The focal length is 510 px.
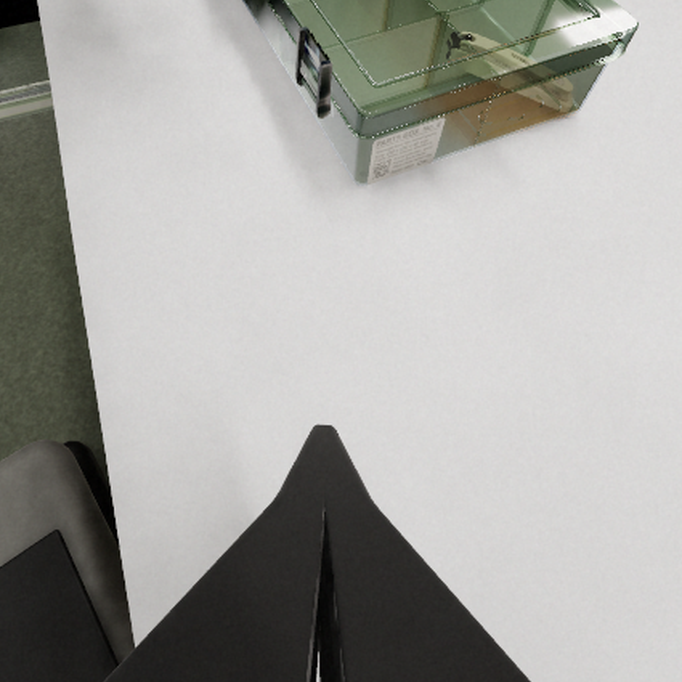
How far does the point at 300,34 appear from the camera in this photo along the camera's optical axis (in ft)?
0.666

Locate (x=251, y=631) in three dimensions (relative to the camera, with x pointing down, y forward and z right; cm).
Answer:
(2.8, 5.3, -1.1)

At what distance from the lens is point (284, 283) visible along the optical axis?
0.213m

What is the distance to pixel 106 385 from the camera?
0.622ft

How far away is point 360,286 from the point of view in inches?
8.48

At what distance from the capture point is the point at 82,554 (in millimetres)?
617

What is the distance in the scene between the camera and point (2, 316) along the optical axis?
92.9 cm

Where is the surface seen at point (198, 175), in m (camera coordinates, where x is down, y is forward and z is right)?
(-0.083, 0.233, -0.075)

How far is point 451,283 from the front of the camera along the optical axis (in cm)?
21.9

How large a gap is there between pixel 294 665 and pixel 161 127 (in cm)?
25.8

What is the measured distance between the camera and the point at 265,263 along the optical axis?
0.216 m

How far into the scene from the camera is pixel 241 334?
0.202m

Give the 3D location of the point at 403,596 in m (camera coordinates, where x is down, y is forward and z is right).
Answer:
(0.027, 0.061, 0.005)
